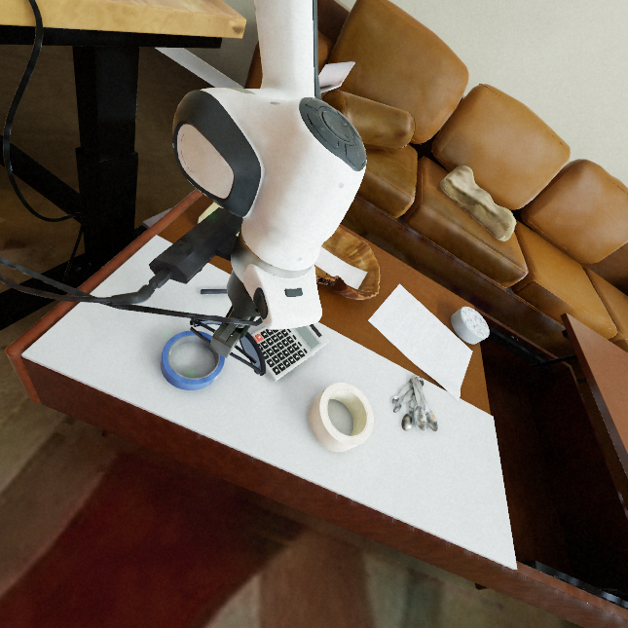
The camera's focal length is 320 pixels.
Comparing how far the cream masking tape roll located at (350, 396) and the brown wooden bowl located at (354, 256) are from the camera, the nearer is the cream masking tape roll.
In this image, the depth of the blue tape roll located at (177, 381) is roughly 18.6 inches.
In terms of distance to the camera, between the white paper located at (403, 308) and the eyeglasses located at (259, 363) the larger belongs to the white paper.
